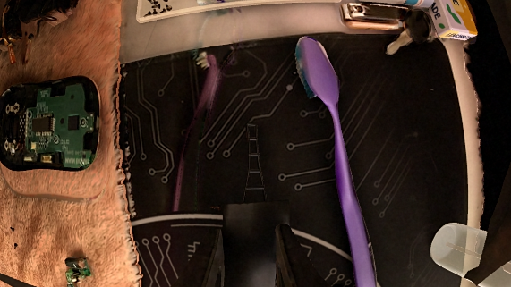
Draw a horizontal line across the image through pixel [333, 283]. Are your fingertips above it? Yes
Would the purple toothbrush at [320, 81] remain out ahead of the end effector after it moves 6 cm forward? No
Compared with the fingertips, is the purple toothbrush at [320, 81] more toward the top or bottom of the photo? Top
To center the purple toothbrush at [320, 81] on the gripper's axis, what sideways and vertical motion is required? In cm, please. 3.4 to the right, then 5.2 up
